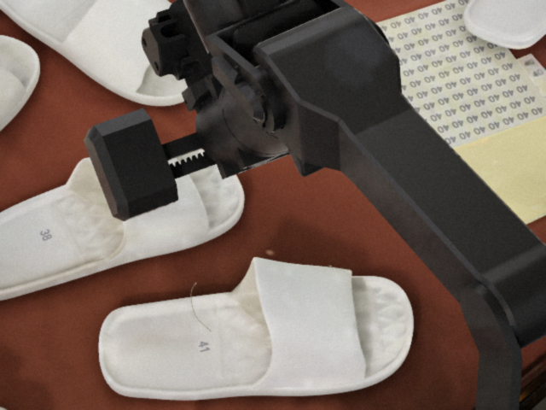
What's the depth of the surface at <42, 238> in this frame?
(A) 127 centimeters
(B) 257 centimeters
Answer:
(A)
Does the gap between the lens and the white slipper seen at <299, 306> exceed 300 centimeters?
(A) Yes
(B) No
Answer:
(B)
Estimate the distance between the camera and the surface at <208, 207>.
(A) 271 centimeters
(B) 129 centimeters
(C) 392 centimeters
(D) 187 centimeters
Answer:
(B)
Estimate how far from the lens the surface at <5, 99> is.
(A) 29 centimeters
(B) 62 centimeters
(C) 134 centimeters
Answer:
(C)
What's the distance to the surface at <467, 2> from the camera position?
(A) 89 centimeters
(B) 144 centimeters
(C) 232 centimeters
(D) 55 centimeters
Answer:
(B)
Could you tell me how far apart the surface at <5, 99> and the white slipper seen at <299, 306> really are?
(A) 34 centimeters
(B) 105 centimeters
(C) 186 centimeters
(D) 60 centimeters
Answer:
(A)
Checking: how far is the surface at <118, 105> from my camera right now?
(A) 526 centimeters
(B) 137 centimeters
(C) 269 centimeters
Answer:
(B)
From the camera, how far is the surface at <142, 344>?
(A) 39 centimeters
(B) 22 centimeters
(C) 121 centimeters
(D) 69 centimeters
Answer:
(C)
